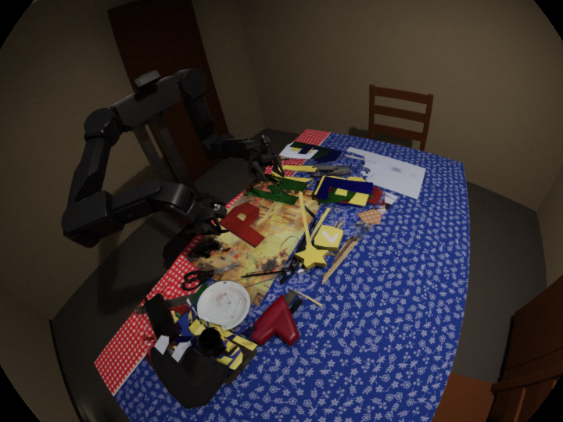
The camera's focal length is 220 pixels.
A straight line from the blue scrap seen at (184, 323) to the black power adapter seen at (158, 304) would be 11.7 cm long.
The camera sees the white saucer seen at (235, 302) at a depth of 56.1 cm.
distance from the white saucer seen at (235, 302) to the white paper sheet seen at (385, 176) is roughly 70.7 cm
Of the blue scrap seen at (184, 323) and the printed picture mat seen at (280, 233), the one sitting further away is the printed picture mat.
The white paper sheet seen at (385, 176) sits deeper in the scene than the black power adapter seen at (158, 304), by 25.4 cm.
